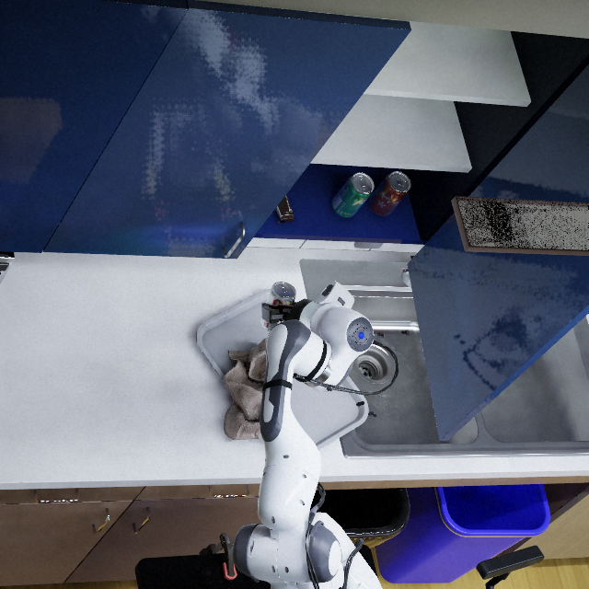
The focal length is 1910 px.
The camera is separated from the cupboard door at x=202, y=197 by 12 feet.
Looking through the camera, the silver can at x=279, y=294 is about 13 feet away.
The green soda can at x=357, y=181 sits 13 feet from the camera.
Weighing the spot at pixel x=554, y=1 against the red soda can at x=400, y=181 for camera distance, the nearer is the spot at pixel x=554, y=1.
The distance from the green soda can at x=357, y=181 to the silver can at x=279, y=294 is 1 foot.
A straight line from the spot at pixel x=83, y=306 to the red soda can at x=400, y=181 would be 3 feet long.
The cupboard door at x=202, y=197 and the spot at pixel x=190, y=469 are 3 feet apart.
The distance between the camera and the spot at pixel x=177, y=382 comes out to 15 feet.
